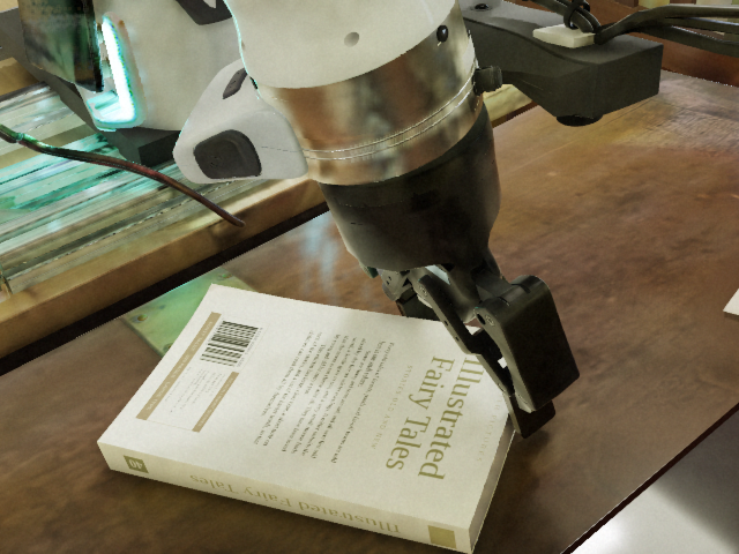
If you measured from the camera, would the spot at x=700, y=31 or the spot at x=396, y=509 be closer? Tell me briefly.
That's the spot at x=396, y=509.
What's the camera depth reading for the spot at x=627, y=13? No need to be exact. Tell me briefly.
145 centimeters from the camera.
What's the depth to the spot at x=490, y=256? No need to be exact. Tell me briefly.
40 centimeters, roughly.
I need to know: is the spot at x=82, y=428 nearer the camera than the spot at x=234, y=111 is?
no
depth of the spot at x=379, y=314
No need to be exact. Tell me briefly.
It's roughly 51 centimeters from the lens.
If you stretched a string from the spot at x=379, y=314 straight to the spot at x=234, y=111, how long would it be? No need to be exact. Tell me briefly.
Looks like 18 centimeters.
